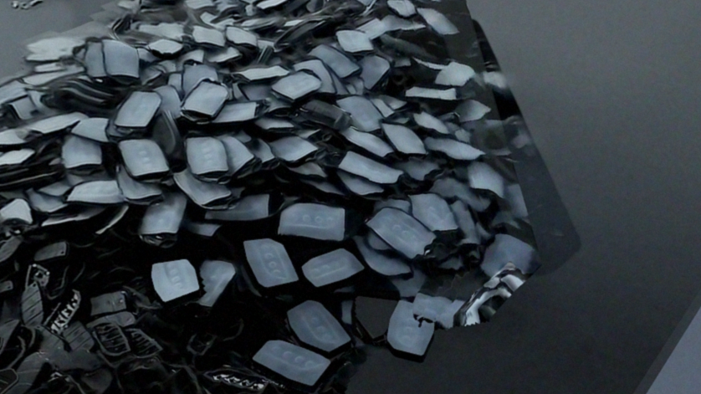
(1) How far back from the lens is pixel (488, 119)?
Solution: 86.7 centimeters
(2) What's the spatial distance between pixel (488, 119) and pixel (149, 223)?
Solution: 36.6 centimeters
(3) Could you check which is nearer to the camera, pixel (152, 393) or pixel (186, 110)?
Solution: pixel (152, 393)
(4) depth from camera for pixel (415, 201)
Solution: 70.0 centimeters
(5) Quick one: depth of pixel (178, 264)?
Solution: 64.1 centimeters
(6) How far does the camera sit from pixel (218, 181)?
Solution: 69.2 centimeters
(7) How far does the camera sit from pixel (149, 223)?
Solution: 66.6 centimeters
